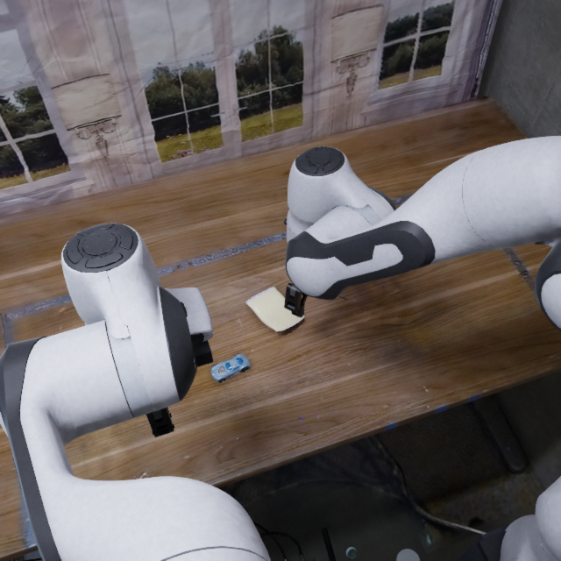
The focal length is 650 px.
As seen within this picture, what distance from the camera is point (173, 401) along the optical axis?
0.599 meters

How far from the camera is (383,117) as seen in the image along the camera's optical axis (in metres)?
1.645

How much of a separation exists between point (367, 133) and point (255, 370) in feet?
2.307

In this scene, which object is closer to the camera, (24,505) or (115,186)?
(24,505)

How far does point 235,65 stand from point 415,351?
0.686 metres

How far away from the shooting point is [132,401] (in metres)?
0.577

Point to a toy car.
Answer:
(230, 365)

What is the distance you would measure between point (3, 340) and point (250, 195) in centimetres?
60.8

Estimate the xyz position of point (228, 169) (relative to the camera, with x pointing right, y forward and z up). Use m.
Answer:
(-0.123, 1.545, 0.262)

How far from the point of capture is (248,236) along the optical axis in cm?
142.8

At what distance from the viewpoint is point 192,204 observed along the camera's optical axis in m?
1.481

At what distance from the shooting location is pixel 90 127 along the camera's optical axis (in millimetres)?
1345

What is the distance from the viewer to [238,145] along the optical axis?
1.534 meters

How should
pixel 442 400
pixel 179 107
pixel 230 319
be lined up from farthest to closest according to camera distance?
pixel 179 107, pixel 230 319, pixel 442 400

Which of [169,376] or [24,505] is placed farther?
[24,505]

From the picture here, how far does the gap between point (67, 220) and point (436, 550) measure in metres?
1.362

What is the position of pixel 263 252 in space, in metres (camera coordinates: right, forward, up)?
(-0.037, 1.403, 0.061)

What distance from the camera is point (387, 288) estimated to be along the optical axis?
1.348 m
